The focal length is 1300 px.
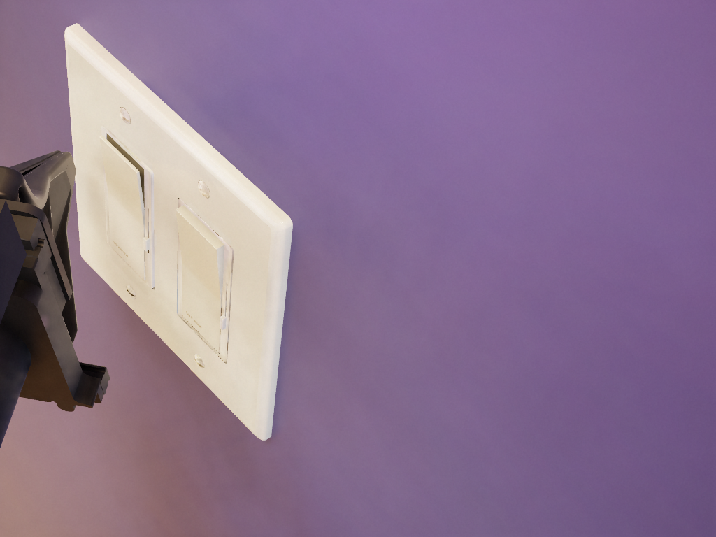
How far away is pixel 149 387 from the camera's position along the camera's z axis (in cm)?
58.8

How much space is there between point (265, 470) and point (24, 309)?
17.9 cm

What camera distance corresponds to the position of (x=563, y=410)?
13.93 inches

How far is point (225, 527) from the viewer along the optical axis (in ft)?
1.954

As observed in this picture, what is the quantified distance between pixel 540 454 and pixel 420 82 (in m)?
0.114

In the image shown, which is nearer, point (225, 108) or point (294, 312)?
point (225, 108)

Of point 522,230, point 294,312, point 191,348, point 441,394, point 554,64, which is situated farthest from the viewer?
point 191,348

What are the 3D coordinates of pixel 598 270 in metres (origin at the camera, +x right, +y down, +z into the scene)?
(0.059, 0.001, 0.317)

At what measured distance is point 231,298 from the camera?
18.45 inches

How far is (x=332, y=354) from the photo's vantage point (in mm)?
441

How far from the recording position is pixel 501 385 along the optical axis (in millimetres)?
371

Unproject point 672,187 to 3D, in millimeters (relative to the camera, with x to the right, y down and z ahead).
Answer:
(69, -18, 285)

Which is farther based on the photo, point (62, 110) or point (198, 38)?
point (62, 110)

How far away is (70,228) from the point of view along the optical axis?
0.574m

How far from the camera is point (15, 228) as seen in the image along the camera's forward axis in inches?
12.69

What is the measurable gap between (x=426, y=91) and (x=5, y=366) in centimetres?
15.3

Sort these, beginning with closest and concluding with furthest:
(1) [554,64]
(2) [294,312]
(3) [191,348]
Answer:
(1) [554,64]
(2) [294,312]
(3) [191,348]

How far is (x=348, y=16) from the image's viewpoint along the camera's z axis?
347 mm

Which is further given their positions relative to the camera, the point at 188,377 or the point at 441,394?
the point at 188,377

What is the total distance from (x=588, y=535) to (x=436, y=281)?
0.085 metres

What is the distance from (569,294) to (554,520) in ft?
0.281

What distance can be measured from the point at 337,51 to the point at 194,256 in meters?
0.138

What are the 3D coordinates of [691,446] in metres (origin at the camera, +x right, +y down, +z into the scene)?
(0.082, 0.044, 0.320)
